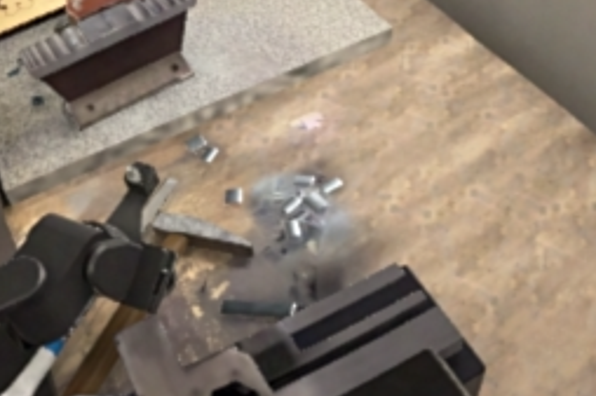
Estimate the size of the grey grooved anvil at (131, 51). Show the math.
Actual size: about 21.0 cm
Edge pixels: (52, 90), (185, 25)
Size in the image = sqrt((185 - 52)^2 + (90 - 25)^2) = 148 px
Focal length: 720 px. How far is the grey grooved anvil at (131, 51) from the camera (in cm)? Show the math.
Depth = focal length * actual size / size in the image = 720 * 21.0 / 148 = 102.2 cm
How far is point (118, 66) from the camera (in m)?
1.007
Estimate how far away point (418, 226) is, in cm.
79.8
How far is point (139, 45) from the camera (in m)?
1.004
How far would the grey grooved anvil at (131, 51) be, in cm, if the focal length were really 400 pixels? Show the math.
Depth = focal length * actual size / size in the image = 400 * 21.0 / 148 = 56.8 cm
